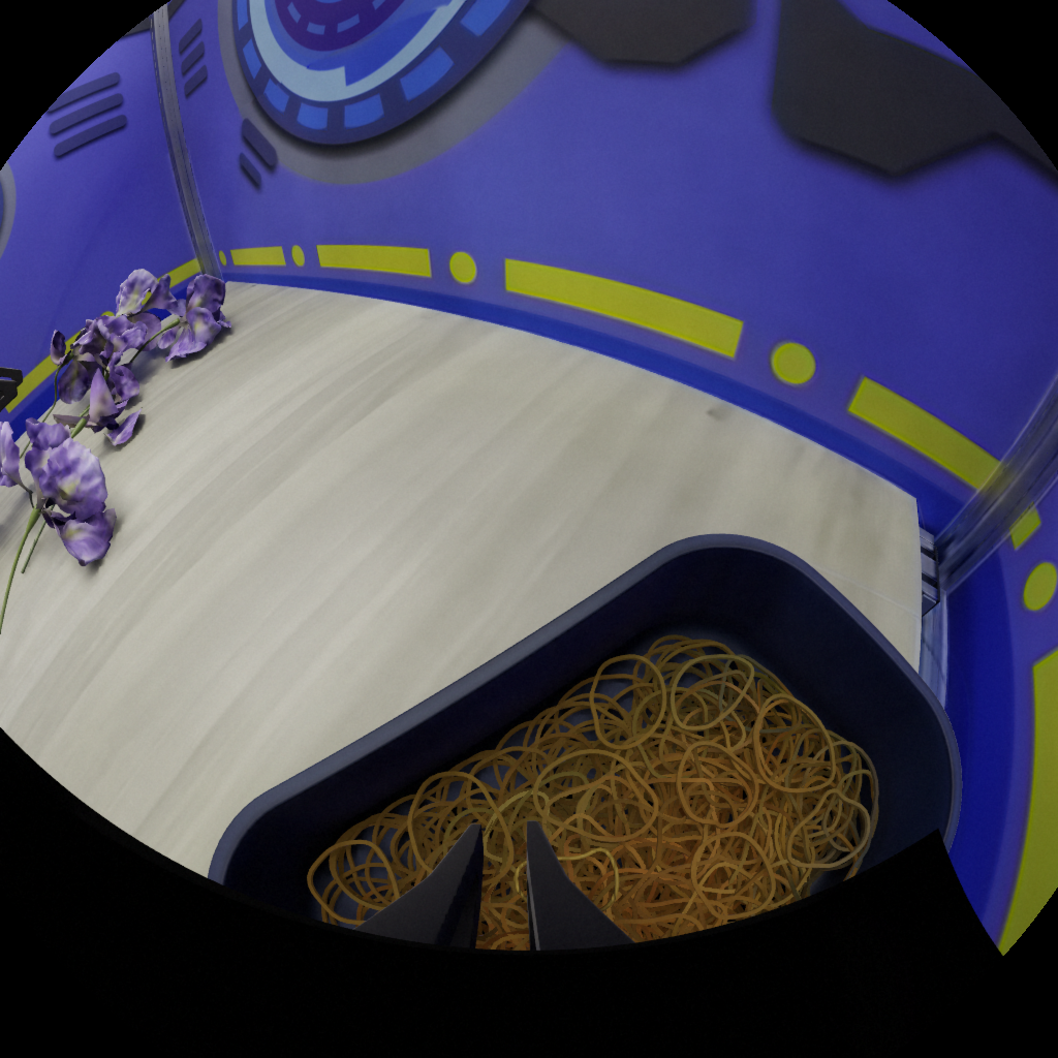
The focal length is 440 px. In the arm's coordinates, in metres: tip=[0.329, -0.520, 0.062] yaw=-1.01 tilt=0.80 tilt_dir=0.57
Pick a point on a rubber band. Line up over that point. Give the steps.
Rubber band: at (799, 789)
Spot straight below the gripper: (509, 834)
Offset right in the image ≈ 0.115 m
Offset up in the image ≈ 0.005 m
Image right, in the arm's axes = (cos(yaw), sin(yaw)) = (cos(-1.01), sin(-1.01)) = (0.532, -0.847)
Image up, in the arm's axes = (-sin(yaw), cos(yaw)) = (0.847, 0.532)
Move = offset right * image right + offset up * image up = 0.115 * (0.532, -0.847) + 0.005 * (0.847, 0.532) = (0.065, -0.095) m
Goal = tip + move = (0.329, -0.520) + (0.065, -0.095) = (0.394, -0.615) m
Distance to move = sqrt(0.065^2 + (-0.095)^2) = 0.115 m
Lined up already (within 0.02 m)? 0.115 >= 0.02, so no
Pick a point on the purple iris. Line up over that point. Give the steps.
Purple iris: at (73, 484)
Spot straight below the gripper: (509, 834)
Offset right in the image ≈ -0.342 m
Offset up in the image ≈ 0.158 m
Image right, in the arm's axes = (cos(yaw), sin(yaw)) = (cos(-1.01), sin(-1.01)) = (0.532, -0.847)
Image up, in the arm's axes = (-sin(yaw), cos(yaw)) = (0.847, 0.532)
Move = offset right * image right + offset up * image up = -0.342 * (0.532, -0.847) + 0.158 * (0.847, 0.532) = (-0.048, 0.374) m
Goal = tip + move = (0.329, -0.520) + (-0.048, 0.374) = (0.281, -0.146) m
Distance to move = sqrt((-0.048)^2 + 0.374^2) = 0.377 m
Lined up already (within 0.02 m)? 0.377 >= 0.02, so no
